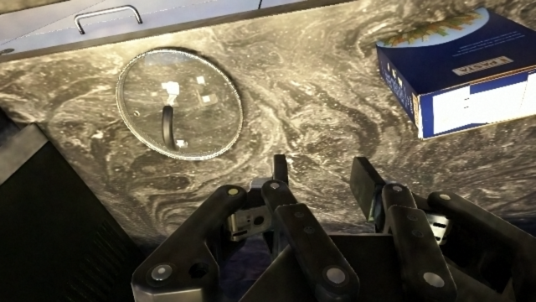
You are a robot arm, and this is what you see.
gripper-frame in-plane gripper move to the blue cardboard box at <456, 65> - 0.13 m right, 0.05 m up
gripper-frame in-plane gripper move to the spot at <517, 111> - 0.17 m right, 0.02 m up
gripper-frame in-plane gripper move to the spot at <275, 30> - 0.02 m left, 0.08 m up
